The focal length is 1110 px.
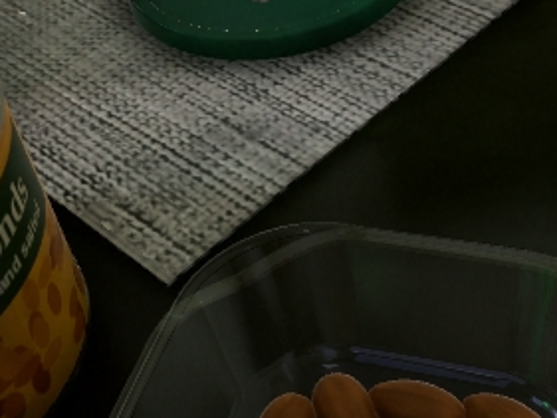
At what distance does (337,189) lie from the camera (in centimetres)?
26.3

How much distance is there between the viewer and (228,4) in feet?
1.00

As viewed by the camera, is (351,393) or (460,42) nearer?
(351,393)

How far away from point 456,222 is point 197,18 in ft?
0.33

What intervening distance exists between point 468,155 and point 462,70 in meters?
0.03

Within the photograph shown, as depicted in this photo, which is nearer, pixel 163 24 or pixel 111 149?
pixel 111 149

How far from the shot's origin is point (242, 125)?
0.920 feet

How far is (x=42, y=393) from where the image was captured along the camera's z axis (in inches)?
8.84

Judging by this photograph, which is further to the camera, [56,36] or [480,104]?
[56,36]

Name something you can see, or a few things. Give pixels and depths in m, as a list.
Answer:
- almond (332,399): 0.211 m

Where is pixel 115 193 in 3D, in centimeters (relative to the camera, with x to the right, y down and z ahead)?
(-3.9, -0.4, 27.0)

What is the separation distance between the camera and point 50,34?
0.32 metres

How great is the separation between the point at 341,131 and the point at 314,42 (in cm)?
3.3

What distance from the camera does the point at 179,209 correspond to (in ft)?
0.86

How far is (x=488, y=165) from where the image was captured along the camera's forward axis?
26.2 cm

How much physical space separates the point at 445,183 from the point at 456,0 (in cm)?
6.9

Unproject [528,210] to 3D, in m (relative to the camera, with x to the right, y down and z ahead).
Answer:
(0.057, 0.000, 0.250)

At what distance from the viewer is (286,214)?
10.23 inches
